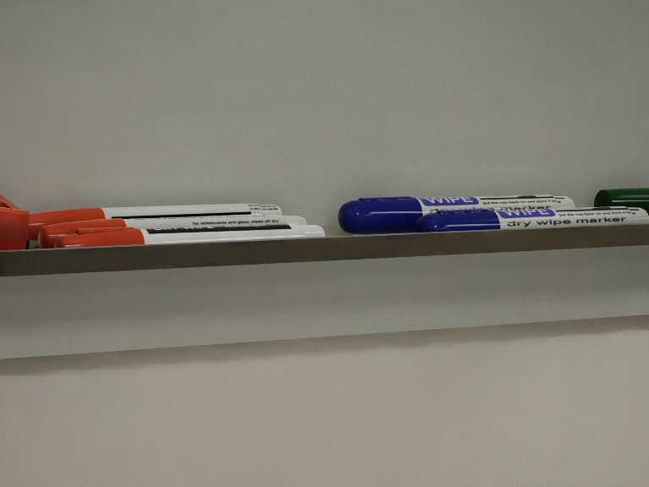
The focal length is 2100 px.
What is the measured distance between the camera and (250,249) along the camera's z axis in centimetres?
98.9

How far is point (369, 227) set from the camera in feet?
3.464

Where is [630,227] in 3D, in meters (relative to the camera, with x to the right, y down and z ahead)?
(0.160, -0.009, 1.091)

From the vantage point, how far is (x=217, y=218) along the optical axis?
3.300 ft

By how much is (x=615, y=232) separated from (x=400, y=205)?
0.381ft

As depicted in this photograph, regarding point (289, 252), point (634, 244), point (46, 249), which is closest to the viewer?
point (46, 249)

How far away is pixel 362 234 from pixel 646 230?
15.4 centimetres

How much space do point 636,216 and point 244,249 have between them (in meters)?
0.234

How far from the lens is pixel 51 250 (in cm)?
93.8

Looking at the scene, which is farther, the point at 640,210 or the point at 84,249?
the point at 640,210

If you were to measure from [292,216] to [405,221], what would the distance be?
67 millimetres

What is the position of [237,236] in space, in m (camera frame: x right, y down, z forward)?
(-0.041, -0.003, 0.989)

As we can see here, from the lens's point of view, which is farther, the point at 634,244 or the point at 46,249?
the point at 634,244

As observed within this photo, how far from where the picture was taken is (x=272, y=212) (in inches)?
41.05

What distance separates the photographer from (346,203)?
41.63 inches

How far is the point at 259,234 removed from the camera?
99.5 cm

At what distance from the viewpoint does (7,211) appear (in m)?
0.931

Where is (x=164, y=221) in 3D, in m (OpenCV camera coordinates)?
(-0.076, -0.011, 0.991)

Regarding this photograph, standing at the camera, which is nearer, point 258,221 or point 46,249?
point 46,249

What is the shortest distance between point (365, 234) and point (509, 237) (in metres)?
0.073

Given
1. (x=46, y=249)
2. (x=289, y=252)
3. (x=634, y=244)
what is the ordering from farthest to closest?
1. (x=634, y=244)
2. (x=289, y=252)
3. (x=46, y=249)

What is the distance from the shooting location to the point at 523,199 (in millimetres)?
1103

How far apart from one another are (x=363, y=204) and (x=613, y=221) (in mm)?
137
